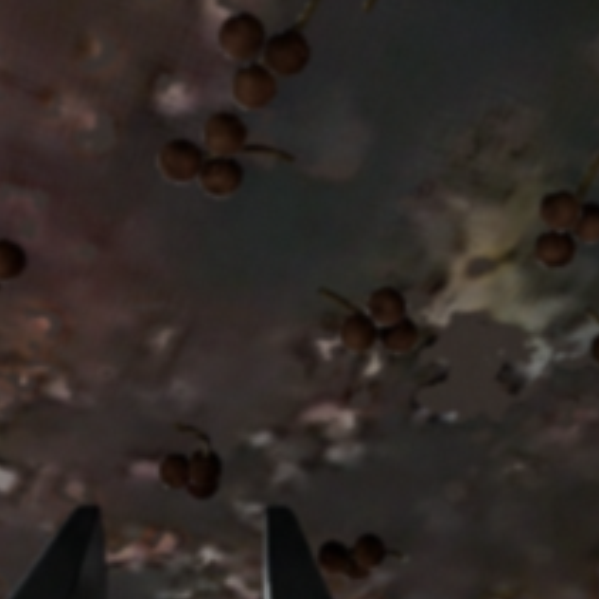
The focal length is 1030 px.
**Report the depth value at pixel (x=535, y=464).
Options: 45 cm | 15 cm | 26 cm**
15 cm

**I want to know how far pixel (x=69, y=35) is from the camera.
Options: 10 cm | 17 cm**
10 cm

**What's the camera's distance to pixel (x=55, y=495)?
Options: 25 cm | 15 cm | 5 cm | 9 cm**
15 cm

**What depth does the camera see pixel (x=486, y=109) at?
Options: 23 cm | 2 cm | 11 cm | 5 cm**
11 cm

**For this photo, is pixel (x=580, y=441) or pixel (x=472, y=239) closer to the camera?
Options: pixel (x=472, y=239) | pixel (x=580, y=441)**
pixel (x=472, y=239)

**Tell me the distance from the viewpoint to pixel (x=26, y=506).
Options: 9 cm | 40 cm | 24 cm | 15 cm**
15 cm

